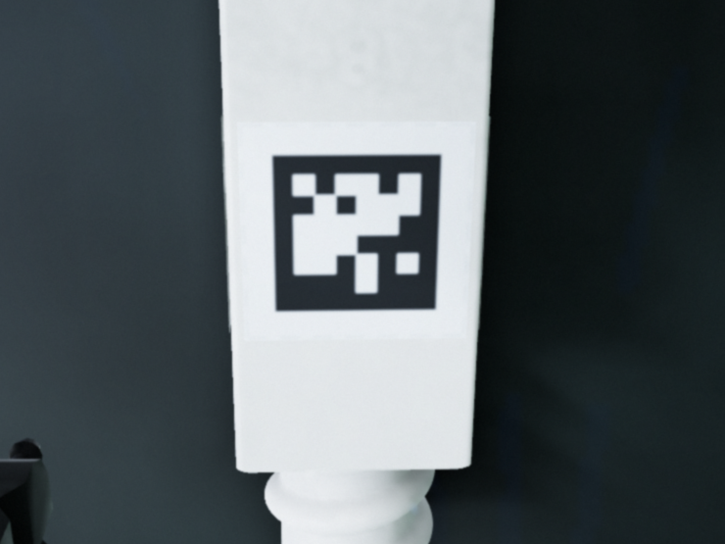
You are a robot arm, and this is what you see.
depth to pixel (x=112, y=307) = 16.3 centimeters
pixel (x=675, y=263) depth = 16.5 centimeters
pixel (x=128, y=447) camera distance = 17.2 centimeters
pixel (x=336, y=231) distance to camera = 12.8 centimeters
